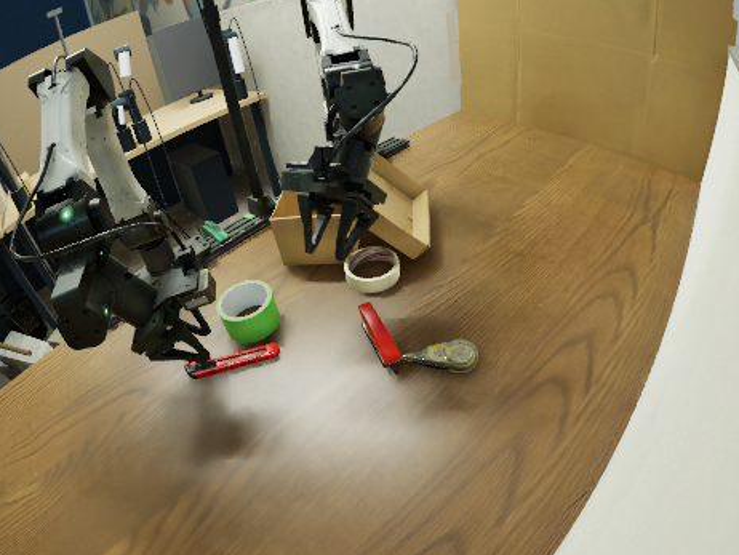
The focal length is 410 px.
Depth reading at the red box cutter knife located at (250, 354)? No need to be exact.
22 in
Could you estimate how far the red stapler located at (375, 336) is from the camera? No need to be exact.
21 in
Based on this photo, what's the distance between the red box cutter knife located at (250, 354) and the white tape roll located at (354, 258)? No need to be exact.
9 in
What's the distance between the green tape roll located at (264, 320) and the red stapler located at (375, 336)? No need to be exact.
7 in
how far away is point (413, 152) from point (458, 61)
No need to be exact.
17 in
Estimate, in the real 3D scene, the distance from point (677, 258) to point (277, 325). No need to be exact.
29 in
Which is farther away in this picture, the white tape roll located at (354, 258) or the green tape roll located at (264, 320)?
the white tape roll
